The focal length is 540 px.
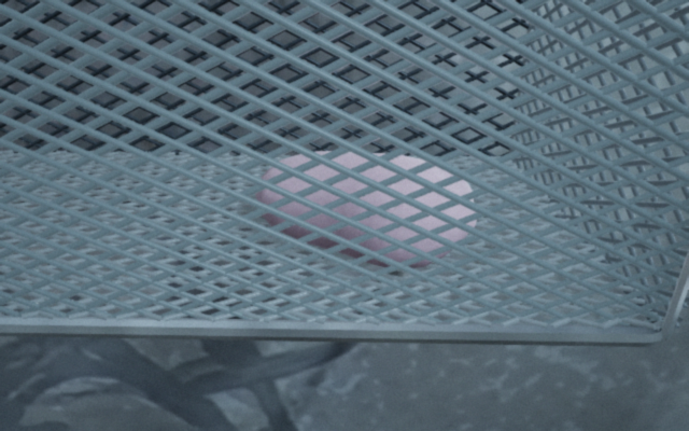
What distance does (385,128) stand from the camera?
0.090m

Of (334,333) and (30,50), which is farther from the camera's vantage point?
(334,333)

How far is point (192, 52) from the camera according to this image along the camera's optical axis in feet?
0.590

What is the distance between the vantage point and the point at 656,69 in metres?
0.083

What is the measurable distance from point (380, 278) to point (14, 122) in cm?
7.0

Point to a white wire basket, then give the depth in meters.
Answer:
(28, 323), 0.112 meters

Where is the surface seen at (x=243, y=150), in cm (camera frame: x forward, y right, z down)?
(9.1, -1.7, -1.1)

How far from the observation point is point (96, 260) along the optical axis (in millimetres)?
105

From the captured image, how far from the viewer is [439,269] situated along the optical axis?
4.15 inches

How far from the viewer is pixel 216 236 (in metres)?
0.141

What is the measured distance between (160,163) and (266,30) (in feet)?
0.098

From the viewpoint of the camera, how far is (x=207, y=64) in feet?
0.276

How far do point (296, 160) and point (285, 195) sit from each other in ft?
0.150

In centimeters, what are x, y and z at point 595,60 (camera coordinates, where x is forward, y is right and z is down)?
(8.3, 3.9, -2.4)

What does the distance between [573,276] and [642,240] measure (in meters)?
0.014

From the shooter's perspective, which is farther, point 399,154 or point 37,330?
point 37,330

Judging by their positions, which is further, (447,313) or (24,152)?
(447,313)

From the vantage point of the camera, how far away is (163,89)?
0.284 ft
